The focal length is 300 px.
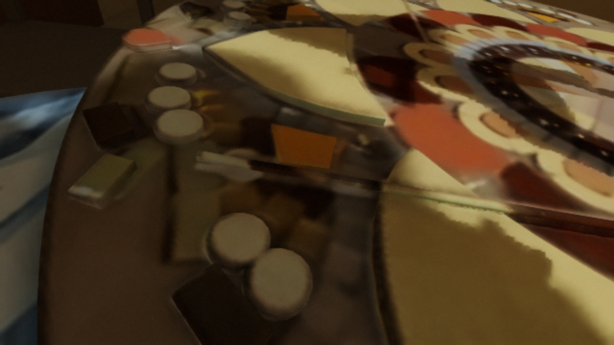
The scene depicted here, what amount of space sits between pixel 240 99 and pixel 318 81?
0.117 ft

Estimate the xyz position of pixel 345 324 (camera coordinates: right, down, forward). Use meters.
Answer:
(0.008, 0.032, 0.065)

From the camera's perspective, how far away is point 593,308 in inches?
2.84

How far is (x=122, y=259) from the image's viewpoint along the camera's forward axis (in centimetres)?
6.8

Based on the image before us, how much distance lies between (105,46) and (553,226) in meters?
1.027

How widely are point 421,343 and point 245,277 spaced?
3.8 cm

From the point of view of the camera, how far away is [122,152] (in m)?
0.091

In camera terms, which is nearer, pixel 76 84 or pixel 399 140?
pixel 399 140

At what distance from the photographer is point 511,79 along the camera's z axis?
177mm

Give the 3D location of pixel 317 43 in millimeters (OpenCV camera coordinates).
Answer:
(5, -70, 164)

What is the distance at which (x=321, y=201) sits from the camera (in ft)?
0.290

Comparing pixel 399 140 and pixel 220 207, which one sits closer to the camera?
pixel 220 207

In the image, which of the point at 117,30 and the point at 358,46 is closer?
the point at 358,46

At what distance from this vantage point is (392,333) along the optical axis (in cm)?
6.1

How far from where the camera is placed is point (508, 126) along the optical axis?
13.6 centimetres

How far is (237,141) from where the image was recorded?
0.336ft

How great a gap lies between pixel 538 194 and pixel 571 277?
0.036 meters
